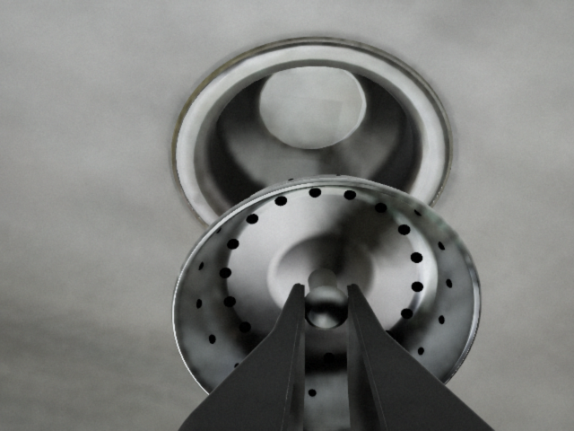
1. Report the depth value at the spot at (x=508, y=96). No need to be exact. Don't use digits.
thirty-one centimetres
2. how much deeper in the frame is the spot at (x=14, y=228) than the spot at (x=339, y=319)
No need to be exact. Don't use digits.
fourteen centimetres
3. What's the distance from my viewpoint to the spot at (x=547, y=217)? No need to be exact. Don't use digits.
thirty-five centimetres
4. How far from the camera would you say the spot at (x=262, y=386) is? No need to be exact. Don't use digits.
seventeen centimetres
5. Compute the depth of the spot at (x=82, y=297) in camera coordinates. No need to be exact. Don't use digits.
thirty-eight centimetres
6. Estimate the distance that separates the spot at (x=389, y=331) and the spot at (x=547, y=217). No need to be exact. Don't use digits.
fifteen centimetres
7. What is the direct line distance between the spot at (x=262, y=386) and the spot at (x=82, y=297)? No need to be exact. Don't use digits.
twenty-three centimetres
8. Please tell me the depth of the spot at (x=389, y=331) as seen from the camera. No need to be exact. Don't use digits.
twenty-three centimetres
